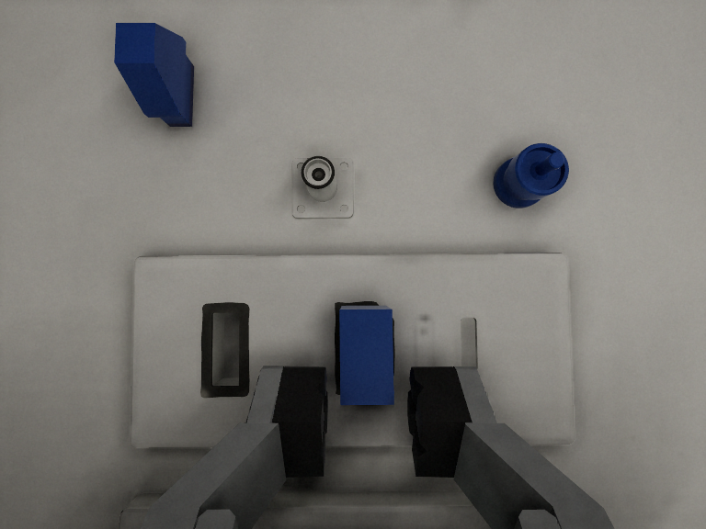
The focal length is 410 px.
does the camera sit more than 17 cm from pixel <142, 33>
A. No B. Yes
A
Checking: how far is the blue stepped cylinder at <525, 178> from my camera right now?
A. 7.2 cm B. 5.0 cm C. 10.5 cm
C
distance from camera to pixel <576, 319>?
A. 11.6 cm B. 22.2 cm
A
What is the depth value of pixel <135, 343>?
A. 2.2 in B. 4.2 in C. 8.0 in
B
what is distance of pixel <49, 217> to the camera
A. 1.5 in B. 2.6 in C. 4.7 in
C
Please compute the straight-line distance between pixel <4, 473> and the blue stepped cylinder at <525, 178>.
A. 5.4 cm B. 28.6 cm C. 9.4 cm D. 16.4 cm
D
